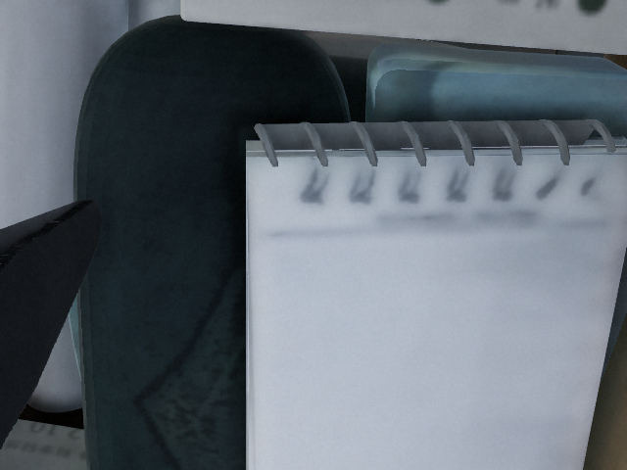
Operator: Can you tell how far pixel (606, 114) is from the camera? Use centimetres.
Robot: About 13.4 cm.
Operator: Checking: how far is pixel (122, 301) from my camera right now? Use centimetres.
Robot: About 14.6 cm.
Operator: Please estimate how far pixel (224, 102) lies from pixel (595, 374). Use centimetres.
Robot: About 9.0 cm.
Operator: How much distance separates the camera from pixel (82, 169)? Use centimetres.
Robot: About 14.0 cm.
Operator: How far away from the viewer does pixel (491, 188) sit? Use centimetres.
Robot: About 12.6 cm.
Operator: I want to know how far pixel (122, 301) is from pixel (491, 188). Use centimetres.
Robot: About 7.6 cm.
